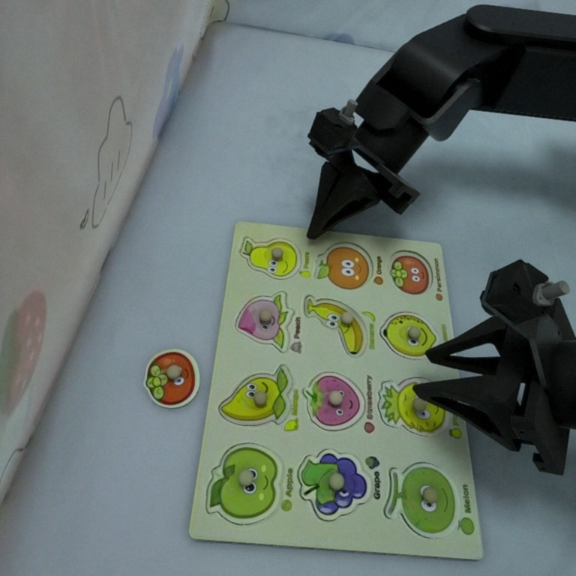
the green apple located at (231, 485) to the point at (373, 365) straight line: 6 inches
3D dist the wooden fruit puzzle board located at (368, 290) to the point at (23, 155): 13 inches
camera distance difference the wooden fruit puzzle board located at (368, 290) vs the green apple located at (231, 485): 4 inches
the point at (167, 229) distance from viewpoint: 19 inches
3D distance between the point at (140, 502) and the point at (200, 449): 2 inches
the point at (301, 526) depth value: 14 inches
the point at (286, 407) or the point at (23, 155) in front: the point at (23, 155)
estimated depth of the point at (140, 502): 14 inches
